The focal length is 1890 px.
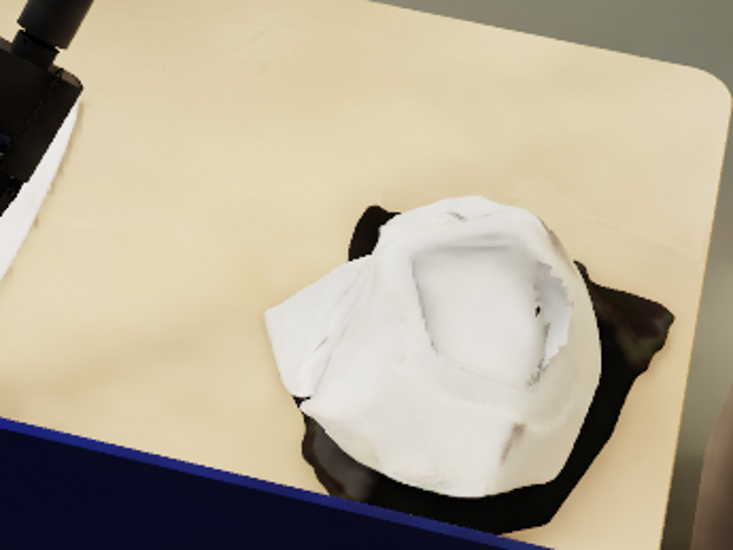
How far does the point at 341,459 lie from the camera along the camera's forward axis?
63.77 inches

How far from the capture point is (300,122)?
194.6 centimetres

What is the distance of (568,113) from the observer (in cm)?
199.2

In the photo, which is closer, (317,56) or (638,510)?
(638,510)

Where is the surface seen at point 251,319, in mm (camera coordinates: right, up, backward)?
(-107, -42, -1762)

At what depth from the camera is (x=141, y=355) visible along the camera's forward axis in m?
1.72

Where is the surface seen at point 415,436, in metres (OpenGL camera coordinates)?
(0.042, -0.137, -1.602)

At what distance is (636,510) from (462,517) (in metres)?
0.16

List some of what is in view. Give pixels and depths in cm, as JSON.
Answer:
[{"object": "crumpled white cloth", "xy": [428, 325], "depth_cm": 166.1}]

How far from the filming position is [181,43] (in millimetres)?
2010

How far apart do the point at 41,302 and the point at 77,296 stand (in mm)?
34

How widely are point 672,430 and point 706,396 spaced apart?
101.9 centimetres

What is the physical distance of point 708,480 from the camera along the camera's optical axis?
8.256 ft

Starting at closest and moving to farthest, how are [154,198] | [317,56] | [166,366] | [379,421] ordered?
[379,421] < [166,366] < [154,198] < [317,56]

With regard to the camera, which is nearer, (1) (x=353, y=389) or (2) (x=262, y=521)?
(2) (x=262, y=521)

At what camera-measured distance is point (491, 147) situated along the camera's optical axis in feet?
6.39

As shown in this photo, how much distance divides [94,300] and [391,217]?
0.997ft

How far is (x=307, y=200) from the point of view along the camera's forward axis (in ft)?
6.14
